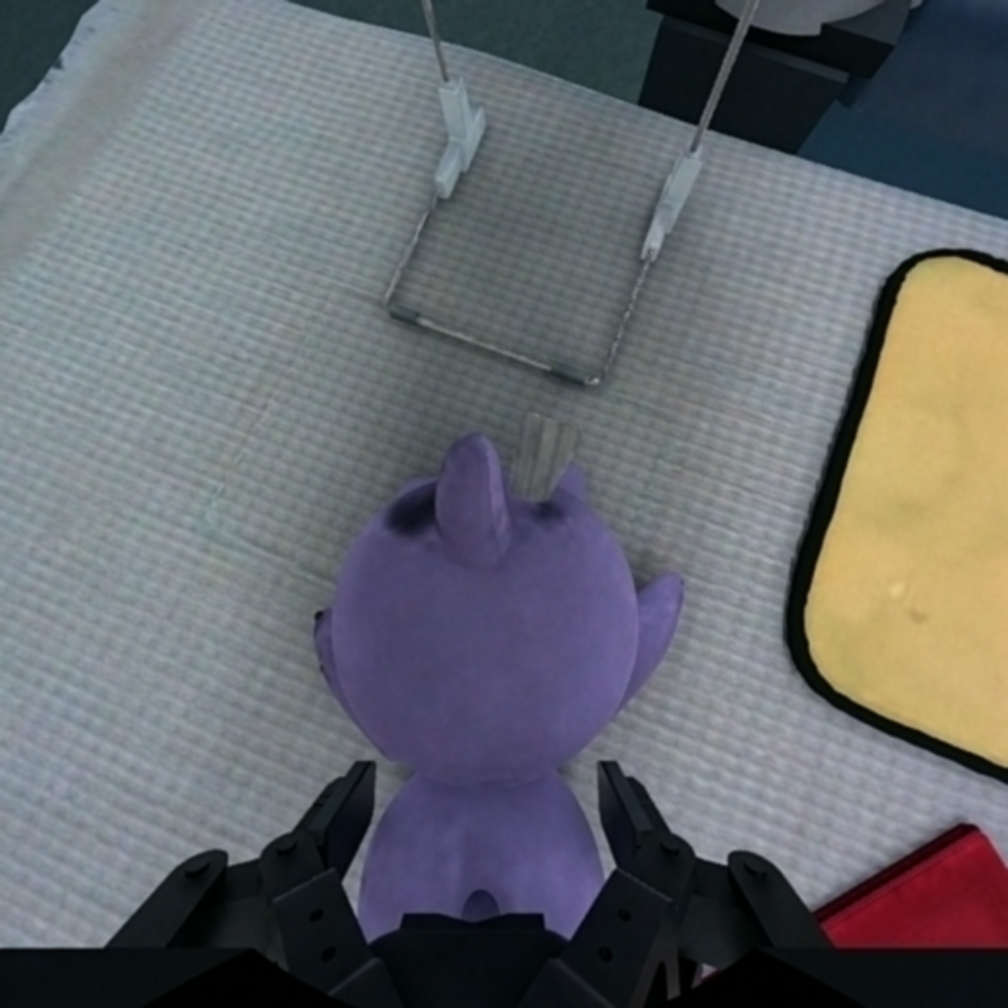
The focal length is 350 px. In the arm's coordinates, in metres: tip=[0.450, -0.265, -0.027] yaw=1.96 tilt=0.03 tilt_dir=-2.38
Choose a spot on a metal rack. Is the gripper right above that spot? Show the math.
Metal rack: at (451, 90)
Where the gripper would land: (490, 744)
Offset right in the picture ≈ -0.024 m
Offset up in the picture ≈ 0.346 m
Picture right, in the arm's axes = (cos(yaw), sin(yaw)) = (cos(1.96), sin(1.96)) = (-0.379, 0.925)
Picture up, in the arm's axes = (-sin(yaw), cos(yaw)) = (-0.925, -0.379)
Move = offset right × picture right + offset up × picture up = -0.024 × (-0.379, 0.925) + 0.346 × (-0.925, -0.379) = (-0.311, -0.153) m
Target = tip + move = (0.450, -0.265) + (-0.311, -0.153) = (0.139, -0.418) m
Distance to move = √((-0.311)² + (-0.153)²) = 0.347 m
Lined up (within 0.02 m)? 0.347 ≥ 0.02, so no
